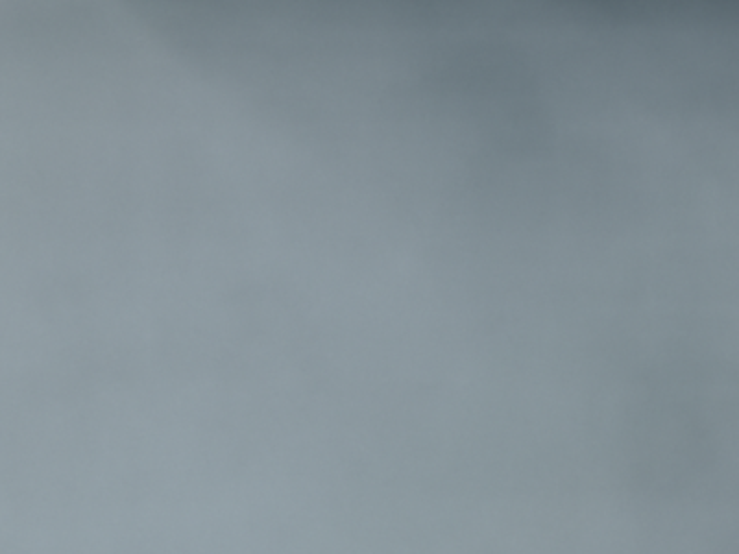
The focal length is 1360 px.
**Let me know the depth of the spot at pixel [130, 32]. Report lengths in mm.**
154 millimetres

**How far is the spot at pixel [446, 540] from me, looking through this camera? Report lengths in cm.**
16.1 centimetres

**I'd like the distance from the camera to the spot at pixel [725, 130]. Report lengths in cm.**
15.5 centimetres

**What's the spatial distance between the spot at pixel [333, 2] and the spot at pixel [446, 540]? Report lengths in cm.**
6.4 centimetres

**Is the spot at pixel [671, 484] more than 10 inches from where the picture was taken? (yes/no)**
no

